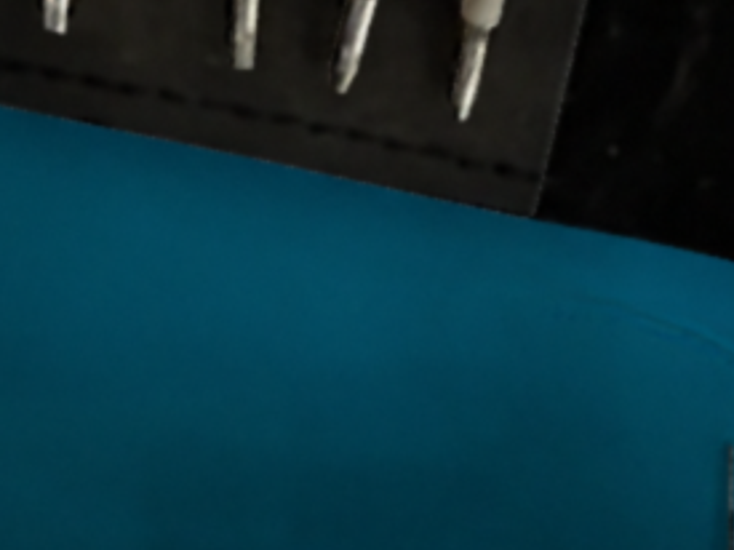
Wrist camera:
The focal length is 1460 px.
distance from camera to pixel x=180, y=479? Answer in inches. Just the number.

5.4

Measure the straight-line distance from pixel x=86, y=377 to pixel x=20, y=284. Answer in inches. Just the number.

0.4

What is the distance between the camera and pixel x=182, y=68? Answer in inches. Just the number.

4.7

